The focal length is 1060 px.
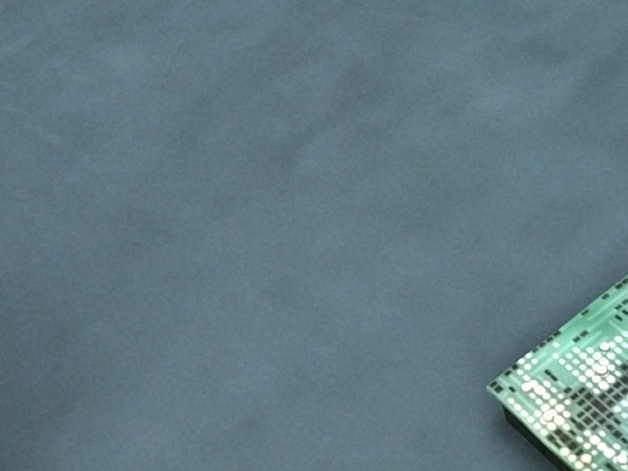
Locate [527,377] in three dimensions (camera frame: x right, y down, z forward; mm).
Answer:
(44, 29, 216)

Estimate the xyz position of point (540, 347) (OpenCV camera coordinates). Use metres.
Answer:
(0.047, 0.023, 0.220)

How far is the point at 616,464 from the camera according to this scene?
0.648 feet

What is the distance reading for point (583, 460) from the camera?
19.9 centimetres

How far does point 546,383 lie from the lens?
214 millimetres

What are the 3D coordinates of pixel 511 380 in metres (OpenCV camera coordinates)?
(0.041, 0.030, 0.216)

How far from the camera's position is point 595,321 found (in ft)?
0.724

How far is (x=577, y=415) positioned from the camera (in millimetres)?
207

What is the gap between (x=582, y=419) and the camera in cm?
20.6

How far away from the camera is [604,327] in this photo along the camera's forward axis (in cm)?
21.9

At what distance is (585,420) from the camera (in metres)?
0.206

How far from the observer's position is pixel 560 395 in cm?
21.1
